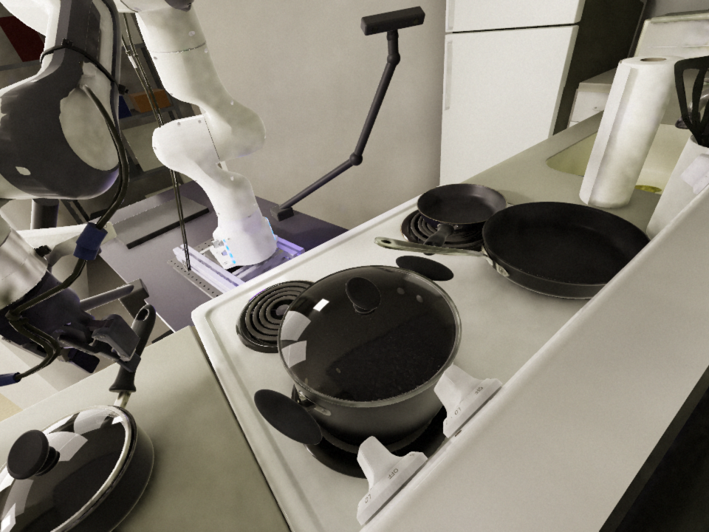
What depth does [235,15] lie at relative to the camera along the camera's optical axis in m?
1.436

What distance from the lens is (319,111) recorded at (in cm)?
185.2

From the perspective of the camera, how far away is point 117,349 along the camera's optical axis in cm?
39.7

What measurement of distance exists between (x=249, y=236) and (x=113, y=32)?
1.869 ft

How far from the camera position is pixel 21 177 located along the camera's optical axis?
10.96 inches

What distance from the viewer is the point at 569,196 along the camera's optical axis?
83.9 cm

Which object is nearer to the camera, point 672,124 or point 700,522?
point 700,522

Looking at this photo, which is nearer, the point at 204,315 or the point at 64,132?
the point at 64,132

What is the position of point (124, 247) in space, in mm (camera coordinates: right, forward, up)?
(-880, 1263, 72)

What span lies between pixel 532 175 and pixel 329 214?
4.667 ft

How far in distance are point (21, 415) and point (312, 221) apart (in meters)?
0.924

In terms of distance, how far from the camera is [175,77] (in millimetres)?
646

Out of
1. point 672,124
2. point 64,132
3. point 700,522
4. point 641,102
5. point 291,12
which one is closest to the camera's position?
point 700,522

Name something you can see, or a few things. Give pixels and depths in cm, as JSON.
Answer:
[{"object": "black frying pan", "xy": [593, 244], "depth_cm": 66.0}, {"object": "white paper towel roll", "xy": [647, 86], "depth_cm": 62.6}, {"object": "cookware", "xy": [358, 309], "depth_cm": 40.1}]

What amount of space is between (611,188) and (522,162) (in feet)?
1.070

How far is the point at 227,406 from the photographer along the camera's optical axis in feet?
1.601

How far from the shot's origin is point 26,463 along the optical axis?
33.6 centimetres

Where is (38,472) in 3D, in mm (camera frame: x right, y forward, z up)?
(-335, 348, -218)
